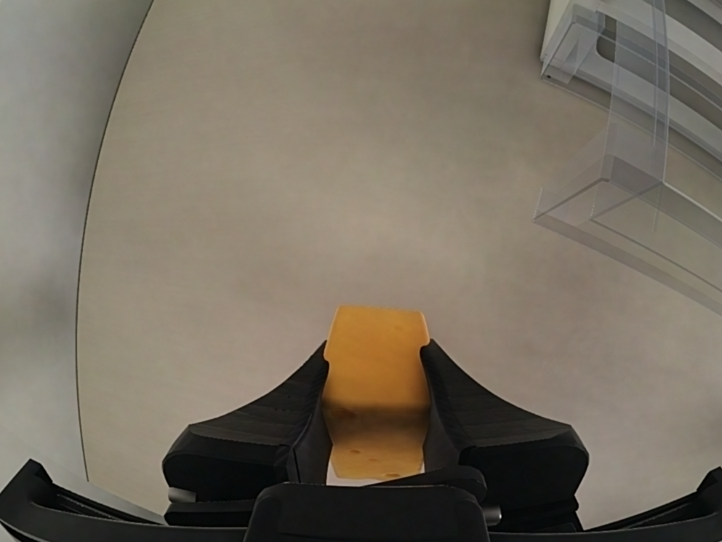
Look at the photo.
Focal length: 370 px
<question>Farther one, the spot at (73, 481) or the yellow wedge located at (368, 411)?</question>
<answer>The spot at (73, 481).</answer>
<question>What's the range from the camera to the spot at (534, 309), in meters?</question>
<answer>0.220 m.</answer>
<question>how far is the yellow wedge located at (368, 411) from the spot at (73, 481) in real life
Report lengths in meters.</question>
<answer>0.357 m.</answer>
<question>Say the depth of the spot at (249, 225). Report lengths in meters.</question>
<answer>0.247 m.</answer>
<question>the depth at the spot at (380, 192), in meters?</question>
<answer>0.237 m.</answer>
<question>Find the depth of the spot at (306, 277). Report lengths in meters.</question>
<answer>0.240 m.</answer>
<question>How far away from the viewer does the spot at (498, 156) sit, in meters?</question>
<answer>0.229 m.</answer>
